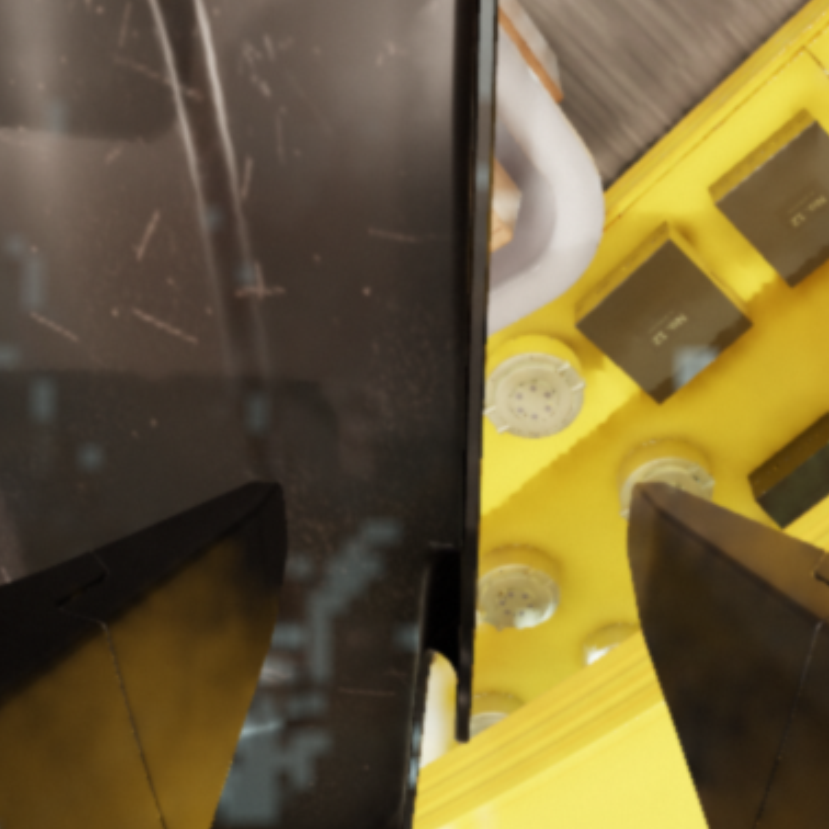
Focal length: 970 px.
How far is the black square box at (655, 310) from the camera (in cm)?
88.5
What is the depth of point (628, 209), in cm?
84.4
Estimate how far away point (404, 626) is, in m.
0.17
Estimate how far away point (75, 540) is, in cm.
17.6
